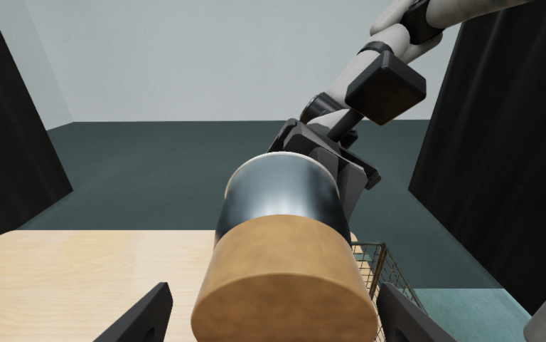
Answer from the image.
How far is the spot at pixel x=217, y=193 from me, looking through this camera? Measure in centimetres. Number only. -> 175.6
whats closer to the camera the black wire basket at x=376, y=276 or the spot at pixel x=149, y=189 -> black wire basket at x=376, y=276
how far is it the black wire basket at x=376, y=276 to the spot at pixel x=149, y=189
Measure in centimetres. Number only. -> 190.3
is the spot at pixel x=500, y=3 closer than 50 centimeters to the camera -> Yes.
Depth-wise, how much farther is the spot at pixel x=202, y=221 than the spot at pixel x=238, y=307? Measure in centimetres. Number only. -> 137.4
